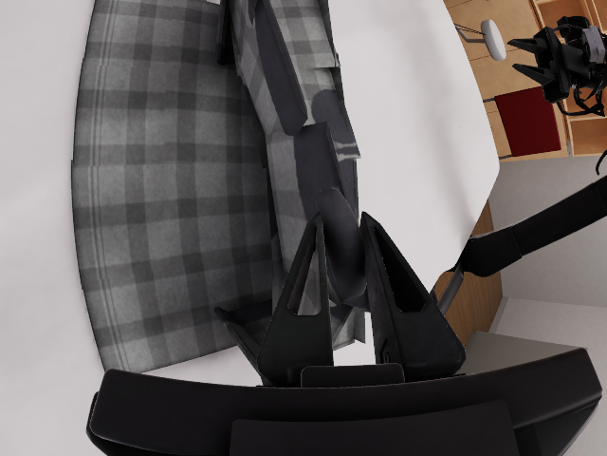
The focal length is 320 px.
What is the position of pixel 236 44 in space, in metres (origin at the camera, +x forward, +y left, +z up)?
(0.205, 0.050, 0.137)

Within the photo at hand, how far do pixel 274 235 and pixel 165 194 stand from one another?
0.286 ft

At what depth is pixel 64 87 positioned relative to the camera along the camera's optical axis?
0.158 metres

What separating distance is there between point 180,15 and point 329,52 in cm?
12.6

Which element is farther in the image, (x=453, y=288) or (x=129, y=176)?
(x=453, y=288)

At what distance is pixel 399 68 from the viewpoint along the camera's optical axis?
39.8 centimetres

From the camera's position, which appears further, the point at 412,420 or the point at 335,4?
the point at 335,4

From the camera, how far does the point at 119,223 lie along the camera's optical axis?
0.610ft

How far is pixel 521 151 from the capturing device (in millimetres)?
1397

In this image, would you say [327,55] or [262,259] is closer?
[327,55]

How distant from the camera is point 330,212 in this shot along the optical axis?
0.370 ft

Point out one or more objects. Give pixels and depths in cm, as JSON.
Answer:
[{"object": "red chair", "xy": [531, 110], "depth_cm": 120.5}]

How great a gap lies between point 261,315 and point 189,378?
80mm

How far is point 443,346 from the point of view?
67 millimetres

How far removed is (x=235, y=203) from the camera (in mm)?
242

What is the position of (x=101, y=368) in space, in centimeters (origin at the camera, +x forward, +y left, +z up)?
(17.7, 14.5, -10.0)

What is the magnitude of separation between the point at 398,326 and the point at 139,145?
0.199 m

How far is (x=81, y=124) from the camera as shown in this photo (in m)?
0.166
